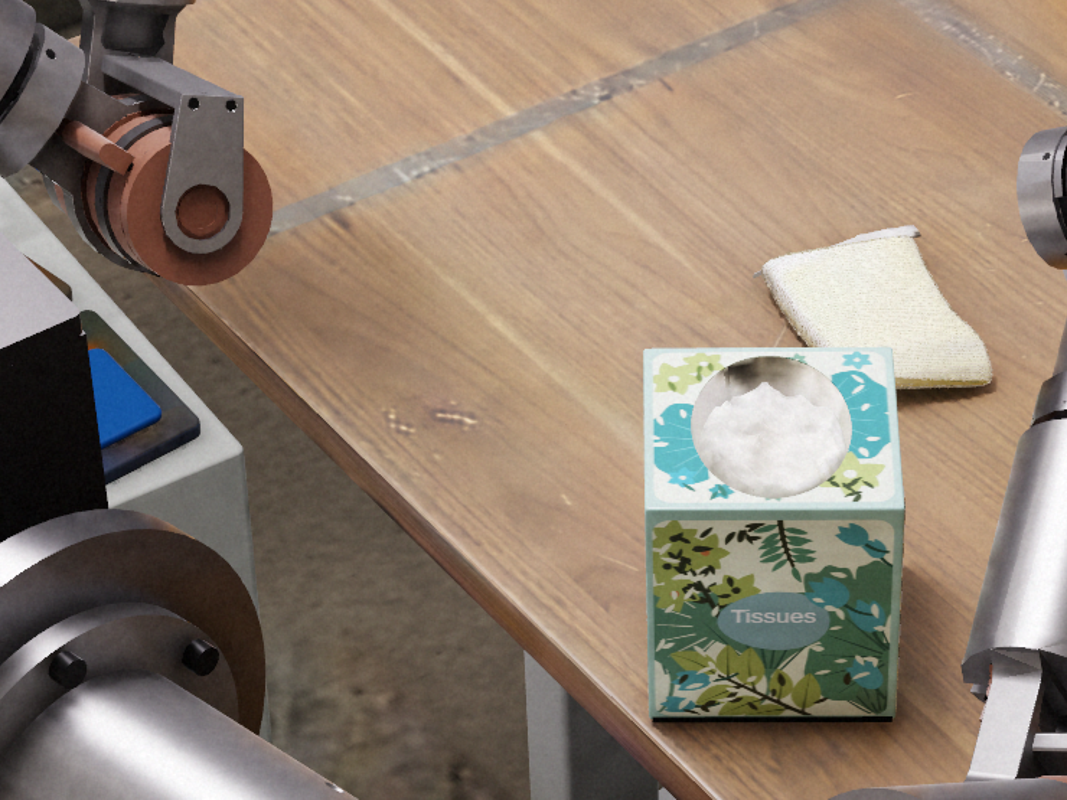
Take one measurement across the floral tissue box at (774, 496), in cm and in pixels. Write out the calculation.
Real size ≈ 16.9 cm
Endpoints: (774, 347), (774, 722)
Size in the image = 722 - 347 = 375 px
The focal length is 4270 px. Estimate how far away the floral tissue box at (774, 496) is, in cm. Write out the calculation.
Distance from the camera = focal length * real size / size in the image = 4270 * 16.9 / 375 = 192.4 cm
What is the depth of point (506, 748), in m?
3.173
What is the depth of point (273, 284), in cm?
220.2
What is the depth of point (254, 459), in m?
3.449
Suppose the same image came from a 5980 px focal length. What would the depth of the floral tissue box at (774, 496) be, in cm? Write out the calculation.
Distance from the camera = focal length * real size / size in the image = 5980 * 16.9 / 375 = 269.5 cm
